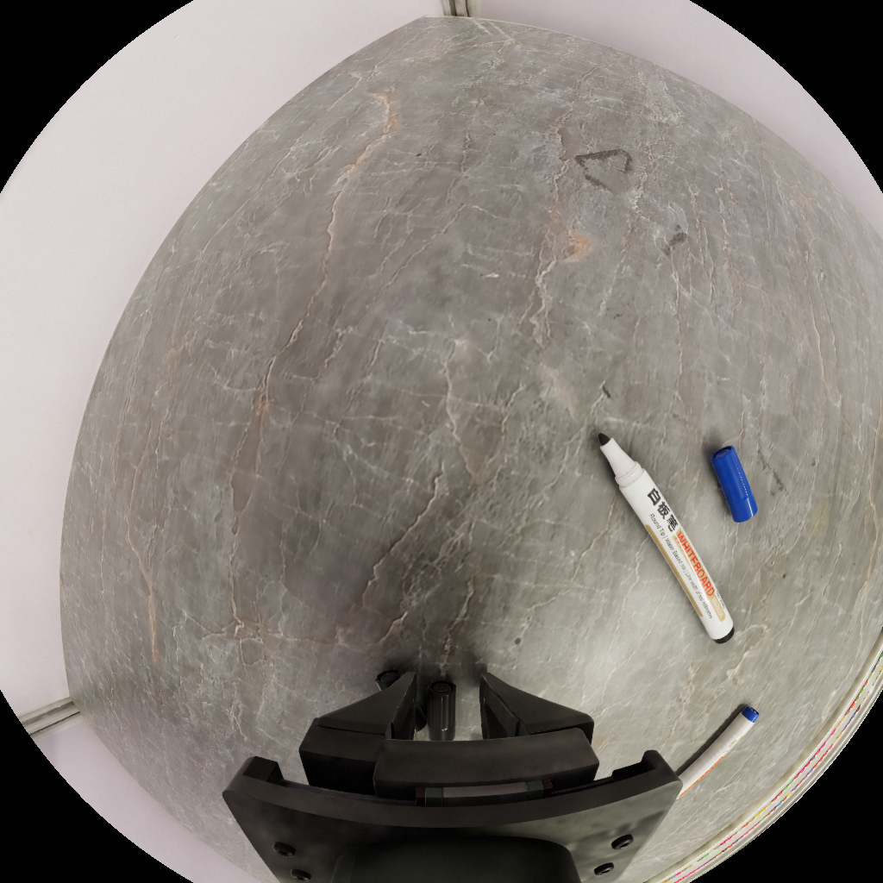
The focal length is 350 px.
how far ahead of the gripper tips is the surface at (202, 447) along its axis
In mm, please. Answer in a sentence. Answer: Projected onto the approach axis, the distance from the fingertips to the surface at (202, 447) comes to 28mm.
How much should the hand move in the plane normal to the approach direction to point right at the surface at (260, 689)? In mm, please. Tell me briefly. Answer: It's 113mm left and 37mm down in the gripper's frame.
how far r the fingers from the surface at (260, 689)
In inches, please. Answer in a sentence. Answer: The distance separating the surface at (260, 689) from the fingertips is 4.8in.
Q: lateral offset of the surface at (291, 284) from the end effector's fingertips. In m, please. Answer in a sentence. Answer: The sideways correction needed to align the end effector with the surface at (291, 284) is 0.086m left.
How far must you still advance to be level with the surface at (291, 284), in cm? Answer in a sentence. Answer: The gripper's remaining advance to be level with the surface at (291, 284) is 2.0cm.
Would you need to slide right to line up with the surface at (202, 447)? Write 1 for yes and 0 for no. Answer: 0
